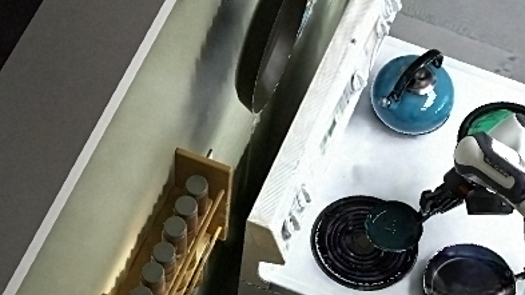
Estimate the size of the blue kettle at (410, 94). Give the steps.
Real span: about 19.8 cm
Endpoints: (372, 104), (453, 84)
Span in pixels = sqrt((453 - 372)^2 + (104 - 84)^2) = 83 px
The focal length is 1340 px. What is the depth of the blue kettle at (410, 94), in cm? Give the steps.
Distance from the camera = focal length * real span / span in pixels = 1340 * 19.8 / 83 = 319.7 cm
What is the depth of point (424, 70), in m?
3.117
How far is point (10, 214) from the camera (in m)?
1.652
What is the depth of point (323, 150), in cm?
297.6
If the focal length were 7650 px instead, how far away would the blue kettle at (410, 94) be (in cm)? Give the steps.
Distance from the camera = focal length * real span / span in pixels = 7650 * 19.8 / 83 = 1824.9 cm
